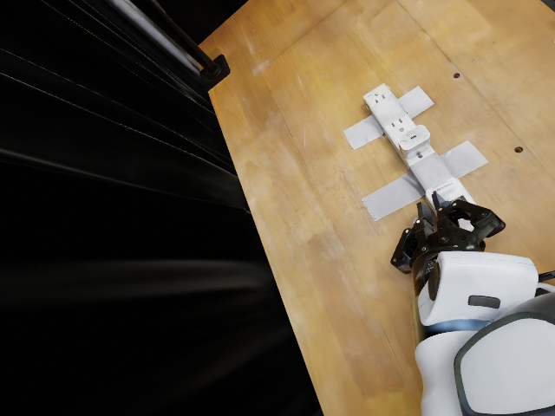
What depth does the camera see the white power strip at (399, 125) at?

0.481 meters

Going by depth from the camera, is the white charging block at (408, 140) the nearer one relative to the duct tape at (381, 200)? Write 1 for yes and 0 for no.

1

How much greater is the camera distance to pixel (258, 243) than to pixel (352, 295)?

0.204 meters

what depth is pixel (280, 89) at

0.649 meters

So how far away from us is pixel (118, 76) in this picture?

0.541 meters

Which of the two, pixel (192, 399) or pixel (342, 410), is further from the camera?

Pixel (342, 410)

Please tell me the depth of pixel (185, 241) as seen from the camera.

0.495 meters

